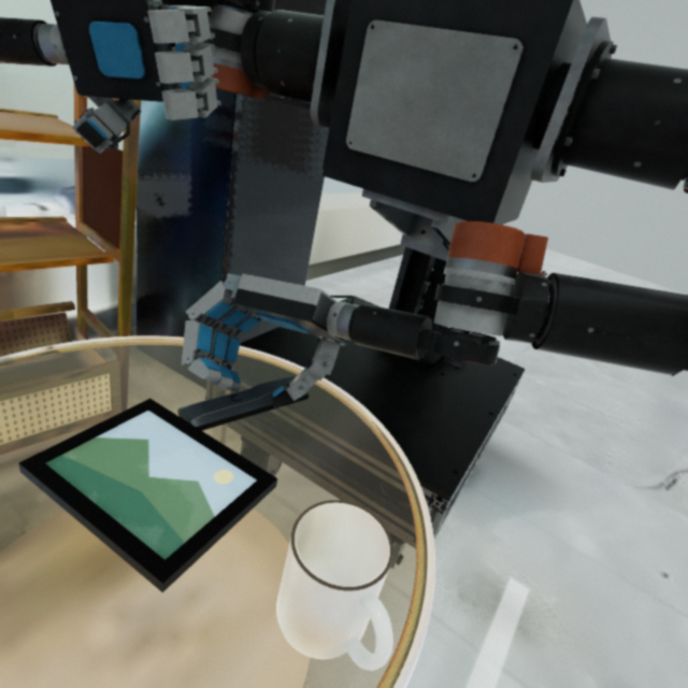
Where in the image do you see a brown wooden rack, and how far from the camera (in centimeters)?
(103, 180), 97.6 centimeters

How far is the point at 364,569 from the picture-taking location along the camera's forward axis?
38.4 centimetres

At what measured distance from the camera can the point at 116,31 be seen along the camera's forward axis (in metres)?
0.50

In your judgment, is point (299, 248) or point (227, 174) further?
point (299, 248)

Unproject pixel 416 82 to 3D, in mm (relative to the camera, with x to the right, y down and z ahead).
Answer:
(103, -372, 633)

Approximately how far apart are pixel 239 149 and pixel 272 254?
33.4 centimetres

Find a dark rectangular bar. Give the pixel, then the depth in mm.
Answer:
(261, 402), 600 mm

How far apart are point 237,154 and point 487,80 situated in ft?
2.07

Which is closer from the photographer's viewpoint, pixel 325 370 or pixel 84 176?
pixel 325 370

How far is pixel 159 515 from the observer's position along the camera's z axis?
1.384 ft

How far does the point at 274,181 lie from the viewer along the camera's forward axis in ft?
3.87

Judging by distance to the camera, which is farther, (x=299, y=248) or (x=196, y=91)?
(x=299, y=248)

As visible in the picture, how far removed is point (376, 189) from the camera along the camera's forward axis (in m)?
0.72

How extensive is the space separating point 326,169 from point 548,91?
13.58 inches

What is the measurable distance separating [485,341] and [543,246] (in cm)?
10.6

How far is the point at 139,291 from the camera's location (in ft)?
4.53

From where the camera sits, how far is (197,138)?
1077mm

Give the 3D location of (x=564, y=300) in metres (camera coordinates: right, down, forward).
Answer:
(0.199, -0.039, 0.401)

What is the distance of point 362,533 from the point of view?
37.7 centimetres

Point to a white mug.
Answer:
(320, 606)
